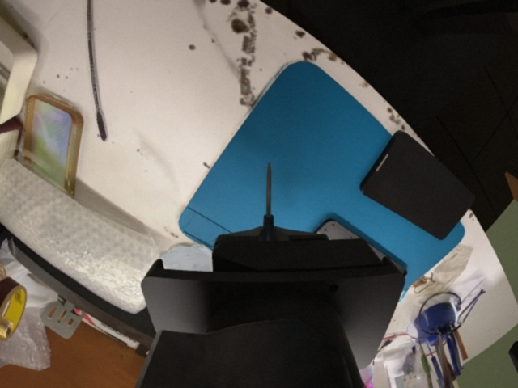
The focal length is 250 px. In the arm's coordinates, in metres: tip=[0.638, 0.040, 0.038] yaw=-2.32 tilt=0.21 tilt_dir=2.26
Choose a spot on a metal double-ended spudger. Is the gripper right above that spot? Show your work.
Metal double-ended spudger: pixel (95, 98)
Spot straight below the gripper: (267, 201)
Error right in the picture ≈ -0.155 m
Error up in the picture ≈ 0.105 m
Picture right, in the arm's axes = (cos(yaw), sin(yaw)) = (cos(-2.32), sin(-2.32)) = (-0.681, -0.732)
Picture up, in the arm's axes = (-sin(yaw), cos(yaw)) = (0.732, -0.681)
Move = error right × picture right + error up × picture up = -0.155 × (-0.681, -0.732) + 0.105 × (0.732, -0.681) = (0.182, 0.042) m
Goal = tip + move = (0.638, 0.040) + (0.182, 0.042) = (0.820, 0.082) m
Length of the move = √(0.182² + 0.042²) = 0.187 m
Lined up (within 0.02 m)? 0.187 ≥ 0.02, so no
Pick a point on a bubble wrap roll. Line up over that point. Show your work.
Bubble wrap roll: pixel (109, 252)
Spot straight below the gripper: (267, 201)
Error right in the picture ≈ -0.156 m
Error up in the picture ≈ -0.037 m
Picture right, in the arm's axes = (cos(yaw), sin(yaw)) = (cos(-2.32), sin(-2.32)) = (-0.681, -0.732)
Picture up, in the arm's axes = (-sin(yaw), cos(yaw)) = (0.732, -0.681)
Move = error right × picture right + error up × picture up = -0.156 × (-0.681, -0.732) + (-0.037) × (0.732, -0.681) = (0.079, 0.139) m
Goal = tip + move = (0.638, 0.040) + (0.079, 0.139) = (0.717, 0.179) m
Length of the move = √(0.079² + 0.139²) = 0.160 m
Lined up before moving (within 0.02 m)? 0.160 ≥ 0.02, so no
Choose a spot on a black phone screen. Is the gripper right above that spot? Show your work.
Black phone screen: pixel (390, 183)
Spot straight below the gripper: (267, 201)
Error right in the picture ≈ 0.113 m
Error up in the picture ≈ 0.026 m
Picture right, in the arm's axes = (cos(yaw), sin(yaw)) = (cos(-2.32), sin(-2.32)) = (-0.681, -0.732)
Picture up, in the arm's axes = (-sin(yaw), cos(yaw)) = (0.732, -0.681)
Move = error right × picture right + error up × picture up = 0.113 × (-0.681, -0.732) + 0.026 × (0.732, -0.681) = (-0.058, -0.100) m
Goal = tip + move = (0.638, 0.040) + (-0.058, -0.100) = (0.580, -0.060) m
Length of the move = √((-0.058)² + (-0.100)²) = 0.116 m
Lined up (within 0.02 m)? 0.116 ≥ 0.02, so no
